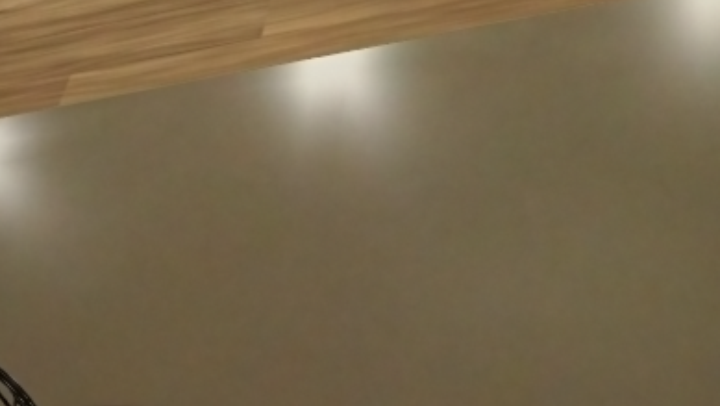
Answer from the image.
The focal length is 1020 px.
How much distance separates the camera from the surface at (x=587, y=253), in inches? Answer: 14.4
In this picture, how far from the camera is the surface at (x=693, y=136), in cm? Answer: 38.3
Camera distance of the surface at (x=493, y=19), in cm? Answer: 186.3
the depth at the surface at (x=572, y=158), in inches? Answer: 15.5
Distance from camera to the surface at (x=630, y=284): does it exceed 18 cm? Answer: Yes
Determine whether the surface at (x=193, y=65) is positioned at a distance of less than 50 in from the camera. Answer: No
